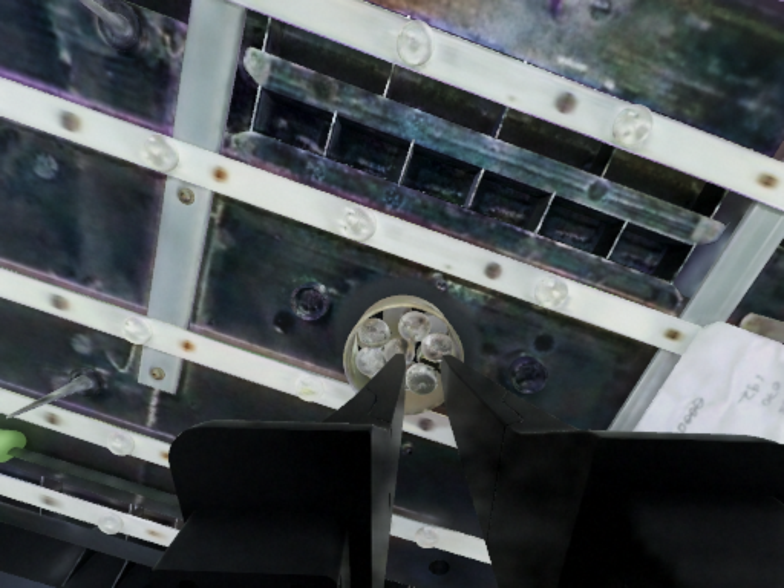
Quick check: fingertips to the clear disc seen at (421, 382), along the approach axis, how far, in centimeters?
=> 1.0 cm
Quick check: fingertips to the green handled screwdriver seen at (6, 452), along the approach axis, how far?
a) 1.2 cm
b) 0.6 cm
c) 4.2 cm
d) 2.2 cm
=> d) 2.2 cm
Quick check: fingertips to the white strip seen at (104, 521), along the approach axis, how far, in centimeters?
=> 1.9 cm
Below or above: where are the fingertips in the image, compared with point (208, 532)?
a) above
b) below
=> a) above
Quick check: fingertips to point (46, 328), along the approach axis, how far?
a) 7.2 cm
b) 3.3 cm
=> b) 3.3 cm
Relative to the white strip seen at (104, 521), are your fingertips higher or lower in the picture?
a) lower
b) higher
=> b) higher
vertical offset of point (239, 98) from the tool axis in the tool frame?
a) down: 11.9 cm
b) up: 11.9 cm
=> b) up: 11.9 cm
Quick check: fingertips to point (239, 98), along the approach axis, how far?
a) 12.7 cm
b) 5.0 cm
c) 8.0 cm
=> b) 5.0 cm
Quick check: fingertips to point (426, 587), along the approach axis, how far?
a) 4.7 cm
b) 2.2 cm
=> b) 2.2 cm
